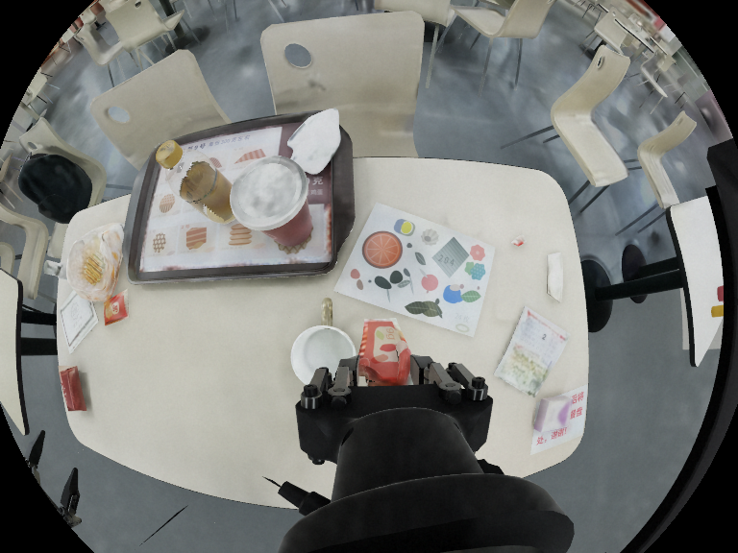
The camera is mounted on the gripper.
Operator: Must the jaws be moved left so they line up with the flat rectangular packet at (539, 340)? Return a boolean.
Robot: false
Operator: Could you work out how far sideways the hand has to go to line up with the clear plastic bottle at (201, 174) (mm)? Number only. Count right as positive.
Robot: -207
Operator: Vertical offset of the clear plastic bottle at (201, 174) w.r.t. gripper axis, end-effector frame. (Unit: mm) Number only. Positive means up.
Robot: 190
Operator: Are the gripper and the colourful sticker sheet at (416, 266) aligned to within 41 millimetres? Return a boolean.
Robot: false
